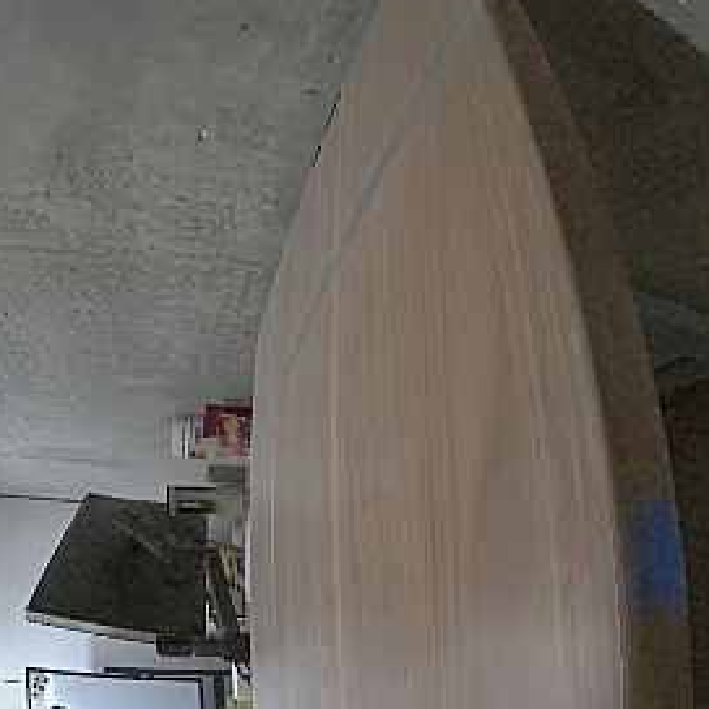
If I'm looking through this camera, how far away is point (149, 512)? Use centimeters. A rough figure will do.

134cm

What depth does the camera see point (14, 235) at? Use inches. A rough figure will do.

26in

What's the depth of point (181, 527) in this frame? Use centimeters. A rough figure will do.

132cm

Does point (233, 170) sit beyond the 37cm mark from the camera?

Yes

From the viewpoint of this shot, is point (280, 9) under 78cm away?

Yes

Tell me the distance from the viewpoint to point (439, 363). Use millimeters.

193mm

